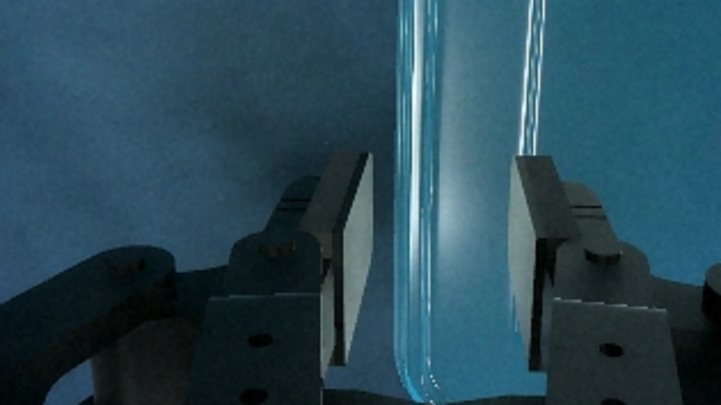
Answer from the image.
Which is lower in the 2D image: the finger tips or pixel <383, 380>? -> pixel <383, 380>
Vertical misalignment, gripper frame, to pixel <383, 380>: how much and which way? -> down by 46 millimetres
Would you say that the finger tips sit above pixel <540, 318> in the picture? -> yes
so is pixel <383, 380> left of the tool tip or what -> yes
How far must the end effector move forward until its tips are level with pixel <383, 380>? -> 17 millimetres
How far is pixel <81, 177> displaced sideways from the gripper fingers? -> left by 72 millimetres
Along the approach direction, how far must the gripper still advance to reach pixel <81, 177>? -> 16 millimetres
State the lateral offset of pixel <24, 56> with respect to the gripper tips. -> left by 80 millimetres
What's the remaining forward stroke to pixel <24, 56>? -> 15 millimetres
